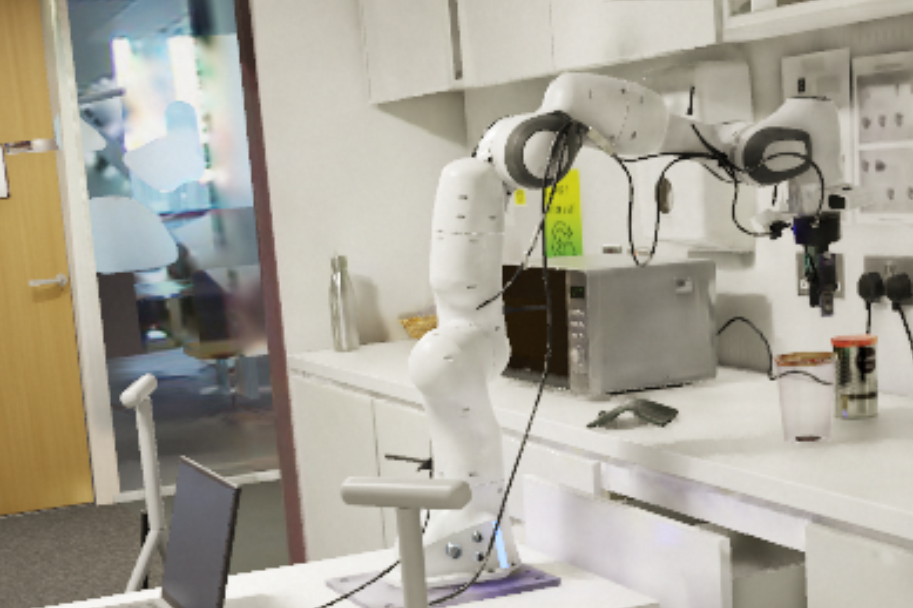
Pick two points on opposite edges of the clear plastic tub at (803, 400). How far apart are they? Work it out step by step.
True size ~ 13.0 cm
Edges: (804, 361), (808, 443)
Apparent size = sqrt((808 - 804)**2 + (443 - 361)**2) = 82 px
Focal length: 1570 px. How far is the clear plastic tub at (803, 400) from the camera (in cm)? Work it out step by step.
Distance from the camera = focal length * true size / apparent size = 1570 * 13.0 / 82 = 248.9 cm
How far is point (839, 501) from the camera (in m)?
2.103
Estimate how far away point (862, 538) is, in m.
2.090
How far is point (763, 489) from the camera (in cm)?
226.1
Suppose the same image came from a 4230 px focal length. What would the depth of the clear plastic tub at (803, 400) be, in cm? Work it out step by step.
Distance from the camera = focal length * true size / apparent size = 4230 * 13.0 / 82 = 670.6 cm
